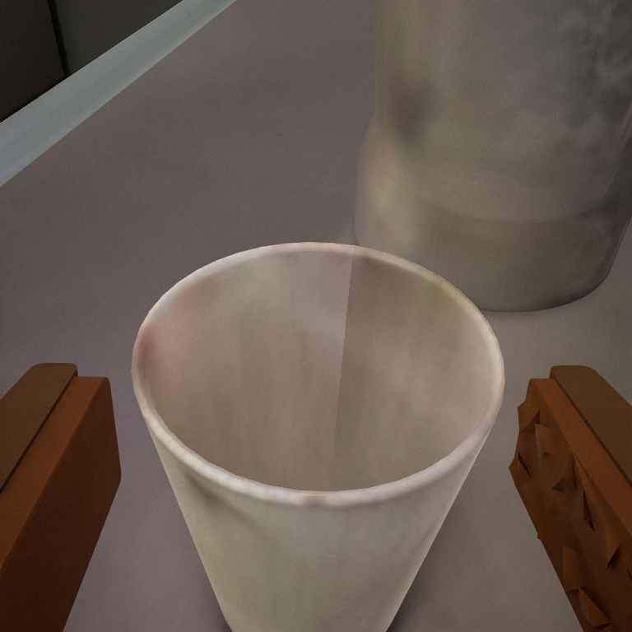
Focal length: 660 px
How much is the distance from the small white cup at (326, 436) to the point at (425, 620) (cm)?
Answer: About 4.7 cm.
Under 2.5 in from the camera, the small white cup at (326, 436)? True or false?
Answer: false
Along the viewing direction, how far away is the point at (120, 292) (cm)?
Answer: Its depth is about 24.0 cm.
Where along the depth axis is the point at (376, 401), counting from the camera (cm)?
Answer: It's about 14.7 cm away.
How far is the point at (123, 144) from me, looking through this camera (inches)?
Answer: 13.0 in from the camera.
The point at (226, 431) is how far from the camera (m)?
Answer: It's roughly 0.145 m from the lens.
